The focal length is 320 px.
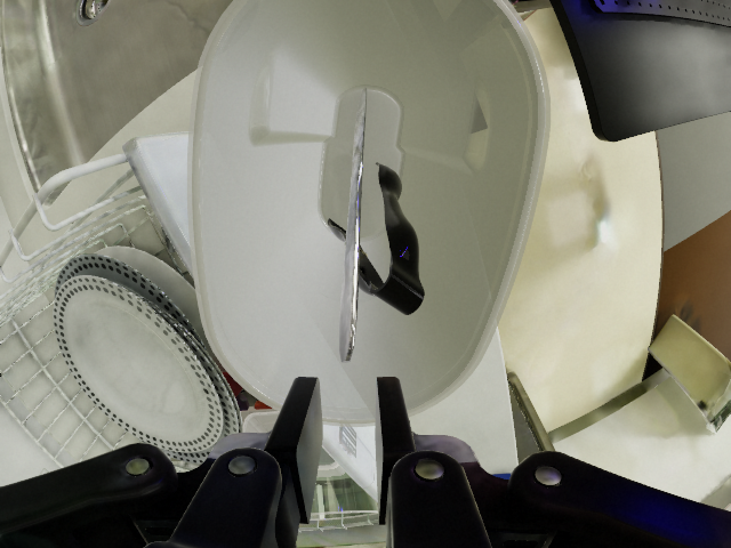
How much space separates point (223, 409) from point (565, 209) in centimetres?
135.6

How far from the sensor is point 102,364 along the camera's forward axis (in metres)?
0.303

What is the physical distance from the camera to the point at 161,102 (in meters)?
0.235

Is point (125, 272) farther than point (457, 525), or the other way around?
point (125, 272)

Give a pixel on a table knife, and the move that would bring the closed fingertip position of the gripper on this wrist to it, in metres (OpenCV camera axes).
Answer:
(351, 298), offset (-0.002, -0.027, 0.064)

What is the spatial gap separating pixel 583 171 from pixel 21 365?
1714 mm

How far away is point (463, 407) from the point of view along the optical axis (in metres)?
0.399

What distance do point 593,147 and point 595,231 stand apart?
0.376m

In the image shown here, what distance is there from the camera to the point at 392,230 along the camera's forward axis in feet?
0.547

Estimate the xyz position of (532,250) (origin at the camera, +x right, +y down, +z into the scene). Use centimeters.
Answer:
(70.3, -9.8, 120.0)

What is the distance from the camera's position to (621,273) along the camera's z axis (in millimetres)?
1245

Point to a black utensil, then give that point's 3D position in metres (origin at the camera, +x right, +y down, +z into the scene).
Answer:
[403,283], at (0.017, 0.004, 0.143)

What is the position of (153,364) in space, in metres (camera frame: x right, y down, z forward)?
(-0.241, 0.103, 0.294)

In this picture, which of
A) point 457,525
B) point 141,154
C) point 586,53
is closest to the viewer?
point 457,525

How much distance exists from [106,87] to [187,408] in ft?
1.672

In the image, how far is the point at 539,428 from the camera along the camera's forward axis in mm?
1006

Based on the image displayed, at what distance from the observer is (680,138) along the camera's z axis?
3.056 feet

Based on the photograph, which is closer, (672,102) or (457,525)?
(457,525)

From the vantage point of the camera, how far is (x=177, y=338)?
252mm
